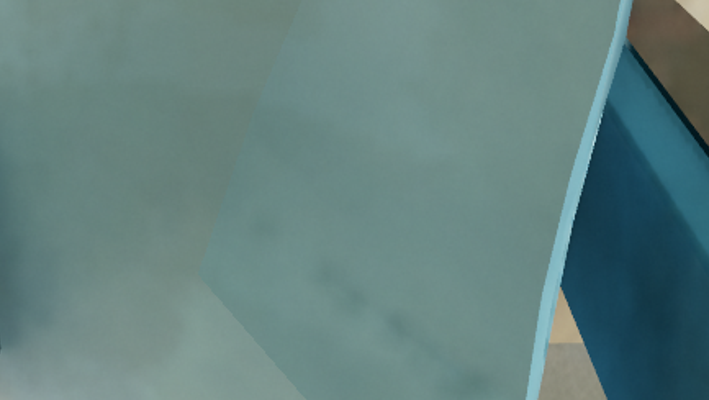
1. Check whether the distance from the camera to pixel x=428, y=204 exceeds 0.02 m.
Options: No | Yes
Yes
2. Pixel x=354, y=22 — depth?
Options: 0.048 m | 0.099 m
0.048 m
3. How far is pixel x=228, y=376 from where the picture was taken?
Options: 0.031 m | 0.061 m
0.061 m
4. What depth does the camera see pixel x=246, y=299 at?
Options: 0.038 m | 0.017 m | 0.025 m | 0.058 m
0.058 m
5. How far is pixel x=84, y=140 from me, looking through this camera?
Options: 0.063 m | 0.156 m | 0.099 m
0.063 m
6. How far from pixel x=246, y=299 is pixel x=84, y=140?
0.012 m
